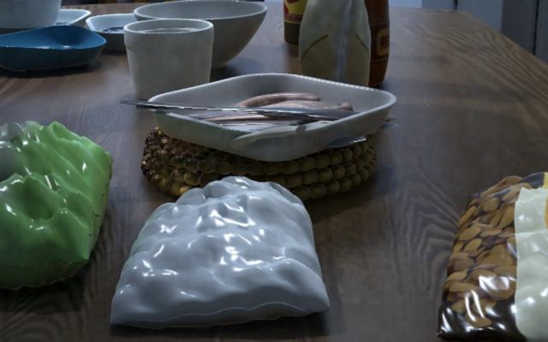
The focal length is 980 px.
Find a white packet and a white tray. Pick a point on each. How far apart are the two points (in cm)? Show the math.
White packet: pixel (185, 267), depth ≈ 48.2 cm
White tray: pixel (335, 119), depth ≈ 66.9 cm
Gap across the image ≈ 11.9 cm
Depth gap = 66.9 - 48.2 = 18.7 cm
Distance = √(gap across the image² + depth gap²) = √(11.9² + 18.7²) = 22.2 cm
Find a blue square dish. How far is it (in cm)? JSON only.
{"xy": [76, 40], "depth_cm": 114.3}
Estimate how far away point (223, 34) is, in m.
1.01
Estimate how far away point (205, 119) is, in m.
0.70
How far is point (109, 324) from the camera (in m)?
0.48
